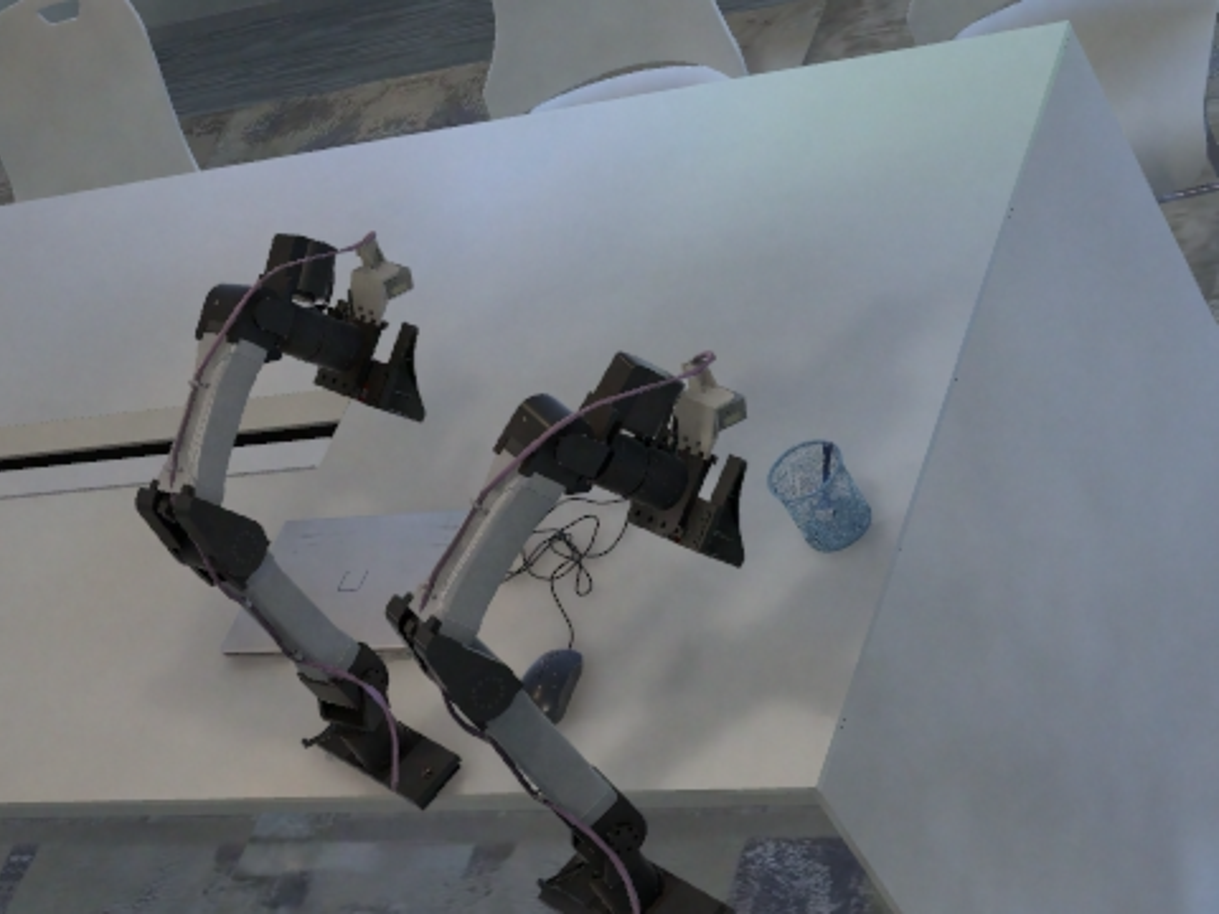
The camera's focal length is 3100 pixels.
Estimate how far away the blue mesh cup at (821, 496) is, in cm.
342.3
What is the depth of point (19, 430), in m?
4.506
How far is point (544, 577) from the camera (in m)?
3.672
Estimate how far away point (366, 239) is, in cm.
336.7
